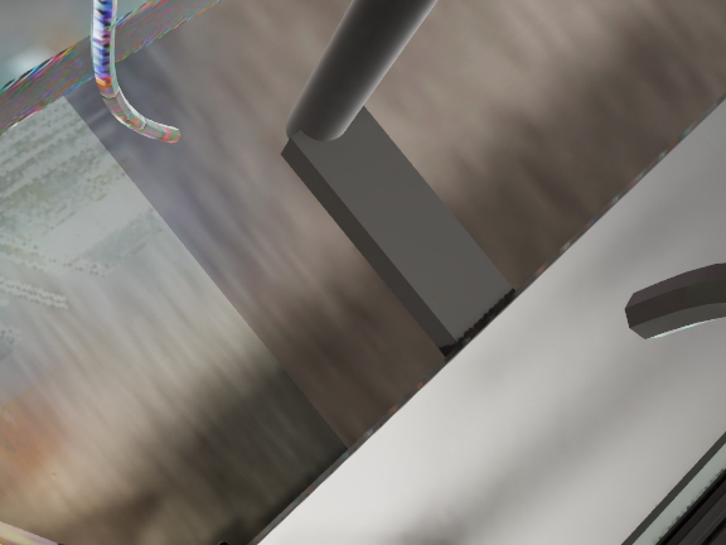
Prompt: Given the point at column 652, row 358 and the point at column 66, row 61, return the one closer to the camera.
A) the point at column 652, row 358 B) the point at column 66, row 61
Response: B)

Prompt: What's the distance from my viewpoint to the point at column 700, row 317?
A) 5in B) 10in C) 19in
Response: C)

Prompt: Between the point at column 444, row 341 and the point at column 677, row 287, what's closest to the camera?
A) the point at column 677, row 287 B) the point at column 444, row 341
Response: A)

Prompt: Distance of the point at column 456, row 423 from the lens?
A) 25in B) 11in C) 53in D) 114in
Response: A)

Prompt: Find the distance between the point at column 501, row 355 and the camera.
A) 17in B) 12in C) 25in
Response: C)

